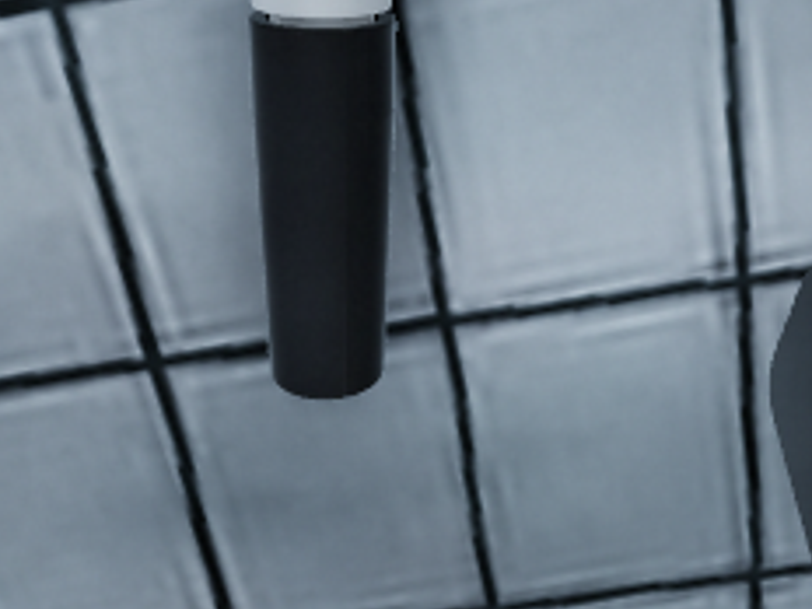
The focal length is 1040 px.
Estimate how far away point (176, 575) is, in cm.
14.7
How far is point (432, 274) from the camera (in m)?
0.131
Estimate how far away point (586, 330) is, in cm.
13.4
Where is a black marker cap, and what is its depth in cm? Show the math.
Pixel: (313, 201)
Opposite edges: (259, 204), (392, 204)
Size in pixels = 392 - 259 = 133 px
True size ≈ 1.4 cm
Distance = focal length · true size / size in pixels = 1040 · 1.4 / 133 = 10.9 cm
